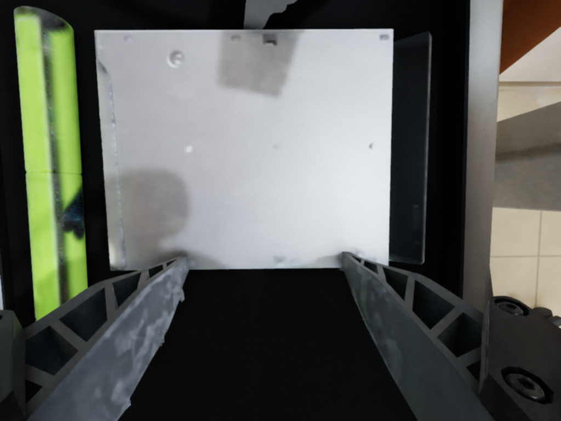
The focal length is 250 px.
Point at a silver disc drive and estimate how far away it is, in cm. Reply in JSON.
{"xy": [309, 166], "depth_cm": 11.0}
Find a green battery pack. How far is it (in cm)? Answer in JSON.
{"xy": [64, 218], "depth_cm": 10.9}
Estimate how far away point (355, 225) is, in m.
0.112
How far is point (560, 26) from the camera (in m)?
0.215
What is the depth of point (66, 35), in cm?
10.8
